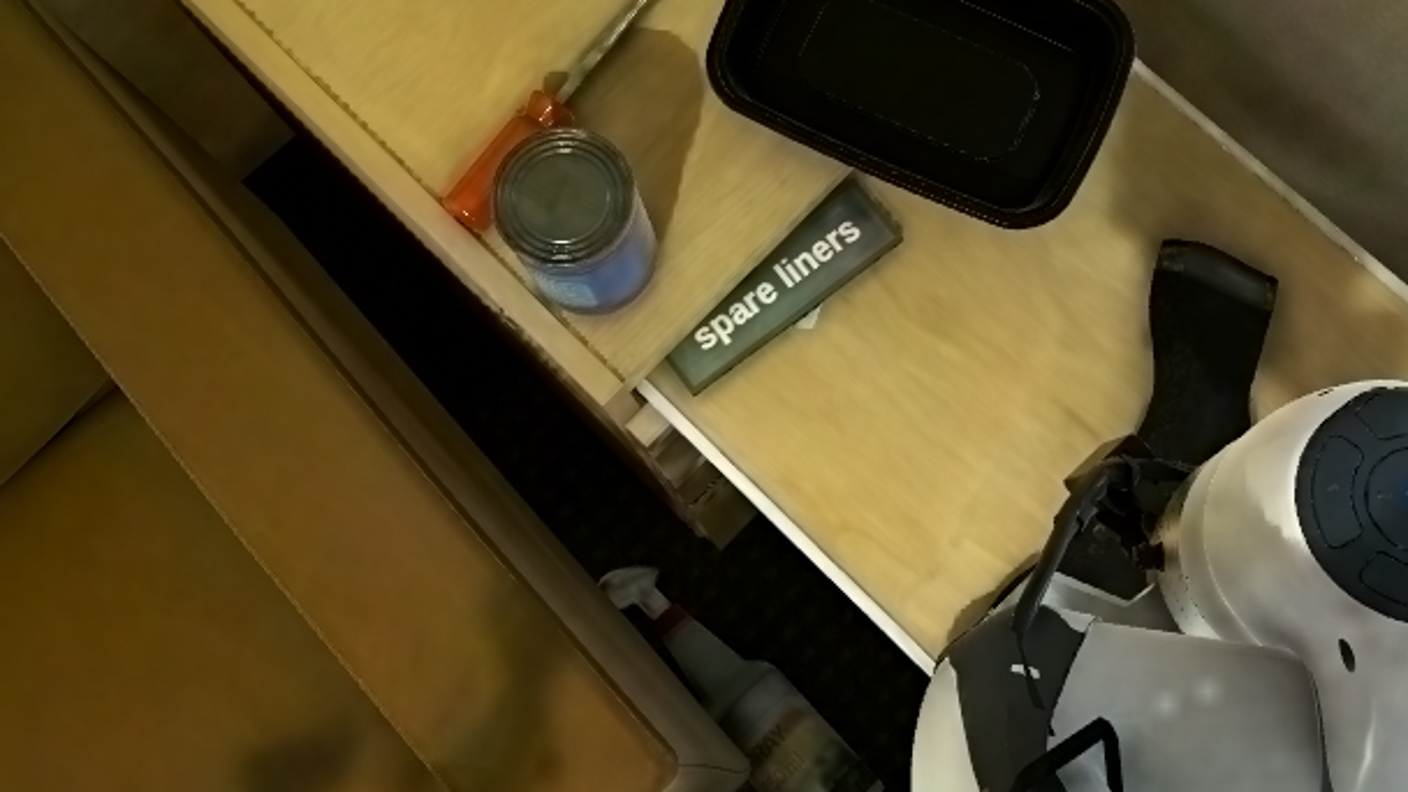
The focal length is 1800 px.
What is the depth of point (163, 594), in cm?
127.5
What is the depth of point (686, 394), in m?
1.04
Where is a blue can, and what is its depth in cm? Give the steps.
Location: (628, 267)
Opposite edges: (544, 295), (655, 237)
Size in pixels = sqrt((655 - 544)**2 + (295 - 237)**2) = 125 px
Real size ~ 6.9 cm
Distance = focal length * real size / size in pixels = 1800 * 6.9 / 125 = 99.4 cm
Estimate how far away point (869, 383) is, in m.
1.04
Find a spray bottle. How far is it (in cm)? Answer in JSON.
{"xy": [774, 712], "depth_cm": 159.1}
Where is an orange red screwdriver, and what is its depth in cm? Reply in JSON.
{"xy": [459, 198], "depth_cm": 101.4}
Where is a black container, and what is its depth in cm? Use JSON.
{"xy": [1031, 59], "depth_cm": 104.8}
